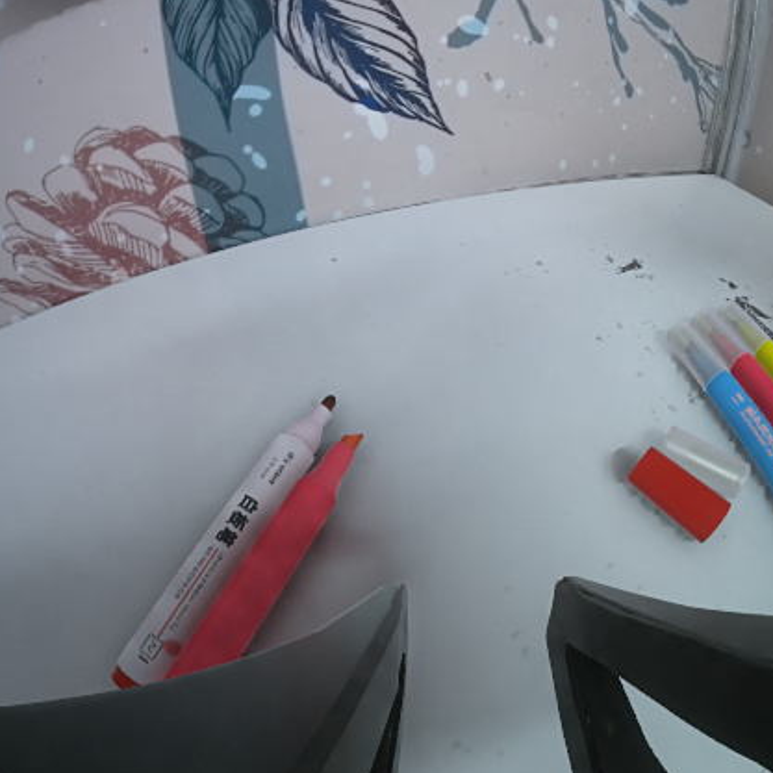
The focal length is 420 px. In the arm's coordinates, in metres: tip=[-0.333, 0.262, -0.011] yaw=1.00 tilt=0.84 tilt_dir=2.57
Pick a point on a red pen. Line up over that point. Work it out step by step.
Red pen: pixel (301, 527)
Going straight down, the gripper lands at: (459, 653)
Error right in the image ≈ -0.047 m
Error up in the image ≈ 0.035 m
Image right, in the arm's axes = (cos(yaw), sin(yaw)) = (cos(1.00), sin(1.00)) = (0.540, 0.841)
Image up, in the arm's axes = (-sin(yaw), cos(yaw)) = (-0.841, 0.540)
Move = error right * image right + error up * image up = -0.047 * (0.540, 0.841) + 0.035 * (-0.841, 0.540) = (-0.055, -0.021) m
Goal = tip + move = (-0.333, 0.262) + (-0.055, -0.021) = (-0.388, 0.241) m
Length of the move = sqrt((-0.055)^2 + (-0.021)^2) = 0.059 m
Lined up before moving (within 0.02 m)? 0.059 >= 0.02, so no
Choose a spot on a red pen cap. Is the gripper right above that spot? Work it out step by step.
Red pen cap: pixel (653, 469)
Going straight down, the gripper lands at: (459, 653)
Error right in the image ≈ 0.068 m
Error up in the image ≈ 0.050 m
Image right, in the arm's axes = (cos(yaw), sin(yaw)) = (cos(1.00), sin(1.00)) = (0.540, 0.841)
Image up, in the arm's axes = (-sin(yaw), cos(yaw)) = (-0.841, 0.540)
Move = error right * image right + error up * image up = 0.068 * (0.540, 0.841) + 0.050 * (-0.841, 0.540) = (-0.005, 0.084) m
Goal = tip + move = (-0.333, 0.262) + (-0.005, 0.084) = (-0.338, 0.346) m
Length of the move = sqrt((-0.005)^2 + 0.084^2) = 0.084 m
Lined up (within 0.02 m)? 0.084 >= 0.02, so no
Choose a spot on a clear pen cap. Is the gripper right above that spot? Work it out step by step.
Clear pen cap: pixel (701, 369)
Going straight down, the gripper lands at: (459, 653)
Error right in the image ≈ 0.116 m
Error up in the image ≈ 0.101 m
Image right, in the arm's axes = (cos(yaw), sin(yaw)) = (cos(1.00), sin(1.00)) = (0.540, 0.841)
Image up, in the arm's axes = (-sin(yaw), cos(yaw)) = (-0.841, 0.540)
Move = error right * image right + error up * image up = 0.116 * (0.540, 0.841) + 0.101 * (-0.841, 0.540) = (-0.022, 0.152) m
Goal = tip + move = (-0.333, 0.262) + (-0.022, 0.152) = (-0.355, 0.414) m
Length of the move = sqrt((-0.022)^2 + 0.152^2) = 0.154 m
Lined up (within 0.02 m)? 0.154 >= 0.02, so no
